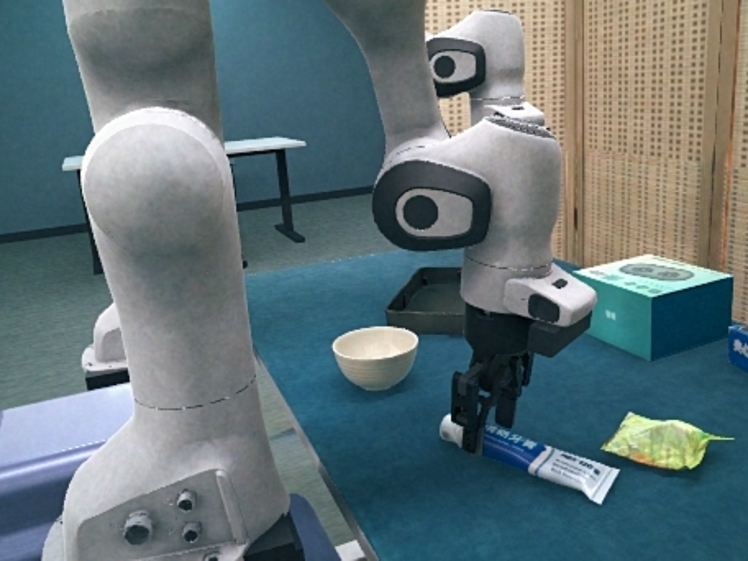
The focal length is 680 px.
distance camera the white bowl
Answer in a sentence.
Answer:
The camera sees the white bowl at a depth of 0.890 metres.
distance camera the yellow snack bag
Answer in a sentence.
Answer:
The camera sees the yellow snack bag at a depth of 0.705 metres.
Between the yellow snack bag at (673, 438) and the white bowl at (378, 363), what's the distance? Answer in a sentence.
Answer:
A string stretched from the yellow snack bag at (673, 438) to the white bowl at (378, 363) would measure 0.365 metres.
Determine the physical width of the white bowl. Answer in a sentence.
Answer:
The real width of the white bowl is roughly 0.105 metres.
